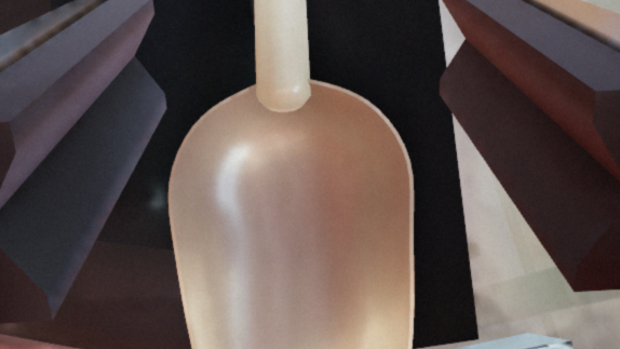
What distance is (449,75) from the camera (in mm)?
125

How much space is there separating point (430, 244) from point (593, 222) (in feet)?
0.47

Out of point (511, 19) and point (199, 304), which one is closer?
point (511, 19)

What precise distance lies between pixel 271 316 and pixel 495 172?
0.12 metres

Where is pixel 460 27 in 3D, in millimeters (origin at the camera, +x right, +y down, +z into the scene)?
(26, -25, 122)

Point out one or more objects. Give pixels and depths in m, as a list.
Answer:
- bronze-brown scoop [310, 311]: 0.202 m

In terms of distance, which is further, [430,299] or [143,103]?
[430,299]

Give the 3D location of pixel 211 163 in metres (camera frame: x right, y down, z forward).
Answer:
(-0.027, -0.003, 0.196)

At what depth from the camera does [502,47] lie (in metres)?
0.09

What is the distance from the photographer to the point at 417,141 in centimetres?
21.3

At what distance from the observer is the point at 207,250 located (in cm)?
19.3

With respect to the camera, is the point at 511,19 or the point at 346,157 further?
the point at 346,157

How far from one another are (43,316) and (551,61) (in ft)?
0.18

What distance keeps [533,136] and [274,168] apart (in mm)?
125

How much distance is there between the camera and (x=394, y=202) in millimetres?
187

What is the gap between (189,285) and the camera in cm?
18.4

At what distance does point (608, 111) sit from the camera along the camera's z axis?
61 millimetres

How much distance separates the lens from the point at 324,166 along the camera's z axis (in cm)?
20.5
